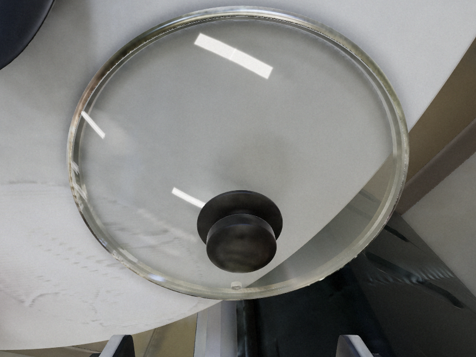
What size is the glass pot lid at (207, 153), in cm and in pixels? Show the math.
Physical size ≈ 22.5 cm
Opposite edges: (66, 153), (409, 153)
Size in pixels = 409 - 66 = 343 px
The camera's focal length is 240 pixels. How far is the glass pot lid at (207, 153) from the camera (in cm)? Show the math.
Distance = focal length · physical size / size in pixels = 240 · 22.5 / 343 = 15.7 cm
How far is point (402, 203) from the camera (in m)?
1.047
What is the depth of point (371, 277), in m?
0.435
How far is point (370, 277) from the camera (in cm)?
43.2
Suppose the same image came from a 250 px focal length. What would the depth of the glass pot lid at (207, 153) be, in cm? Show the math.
Distance = focal length · physical size / size in pixels = 250 · 22.5 / 343 = 16.4 cm
